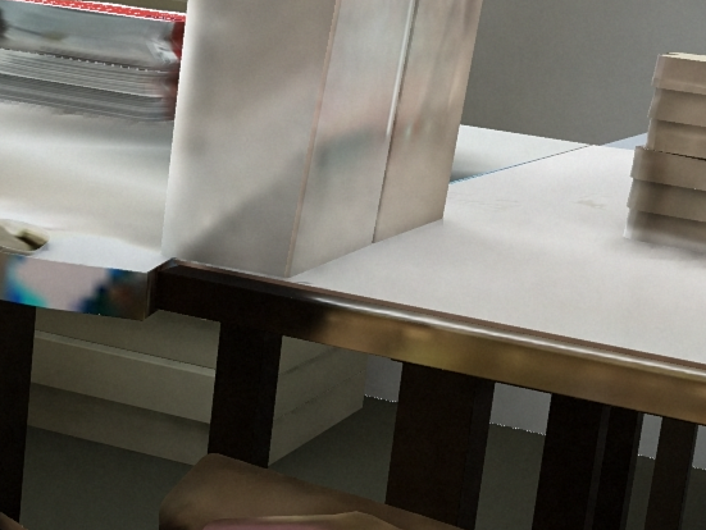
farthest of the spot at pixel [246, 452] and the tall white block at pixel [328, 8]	The spot at pixel [246, 452].
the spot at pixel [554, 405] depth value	1.7 m.
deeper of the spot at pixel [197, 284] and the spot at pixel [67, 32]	The spot at pixel [67, 32].
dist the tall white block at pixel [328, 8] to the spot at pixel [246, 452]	1.1 m.
